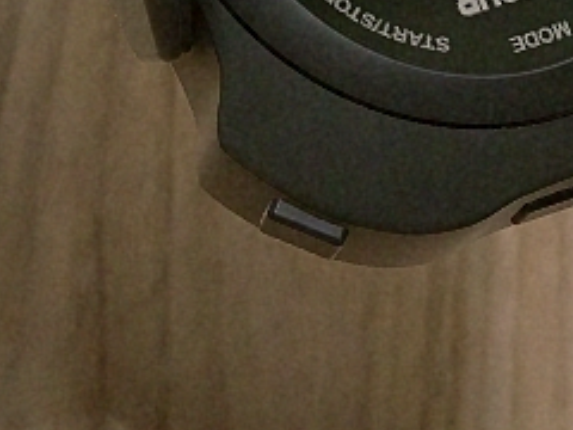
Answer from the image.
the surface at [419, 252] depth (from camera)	6.7 inches
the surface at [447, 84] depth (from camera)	6.4 inches
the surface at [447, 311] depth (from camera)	10.8 inches
